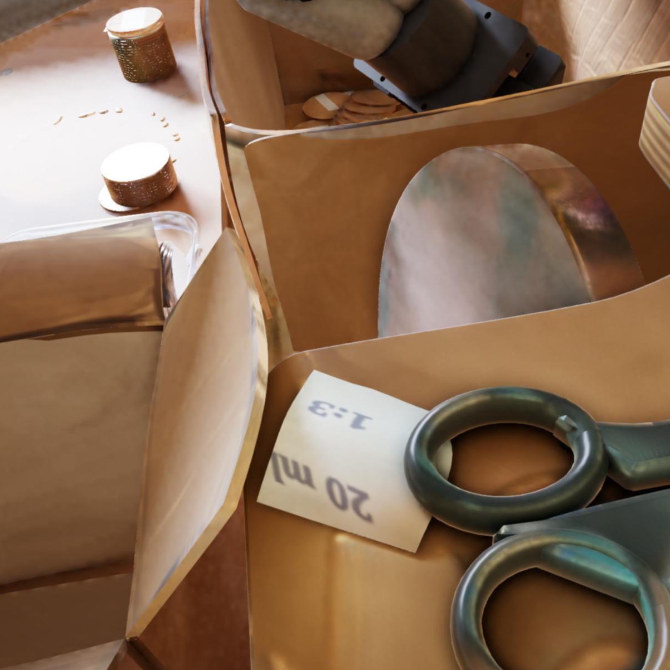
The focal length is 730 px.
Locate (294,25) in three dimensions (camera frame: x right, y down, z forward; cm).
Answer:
(-2.1, -15.5, 36.7)

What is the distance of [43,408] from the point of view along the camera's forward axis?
0.847 ft

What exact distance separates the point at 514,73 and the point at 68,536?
1.938ft

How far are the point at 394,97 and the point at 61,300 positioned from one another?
0.865 feet

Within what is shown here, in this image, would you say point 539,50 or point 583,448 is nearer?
point 583,448

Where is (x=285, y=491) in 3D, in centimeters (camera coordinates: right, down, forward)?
(-1.1, 3.3, 15.3)

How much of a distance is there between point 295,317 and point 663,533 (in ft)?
0.892

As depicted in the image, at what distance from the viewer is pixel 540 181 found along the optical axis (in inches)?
8.62

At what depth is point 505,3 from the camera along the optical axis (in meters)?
0.668

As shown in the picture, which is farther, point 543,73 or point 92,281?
point 543,73

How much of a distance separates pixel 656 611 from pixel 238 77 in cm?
45.4

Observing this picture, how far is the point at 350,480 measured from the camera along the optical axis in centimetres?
15.1

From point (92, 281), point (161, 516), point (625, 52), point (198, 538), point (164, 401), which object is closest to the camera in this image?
point (198, 538)

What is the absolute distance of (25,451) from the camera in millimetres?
275

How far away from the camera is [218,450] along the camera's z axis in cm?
15.6

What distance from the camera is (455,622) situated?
0.404ft

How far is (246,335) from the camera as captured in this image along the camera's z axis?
0.172 m
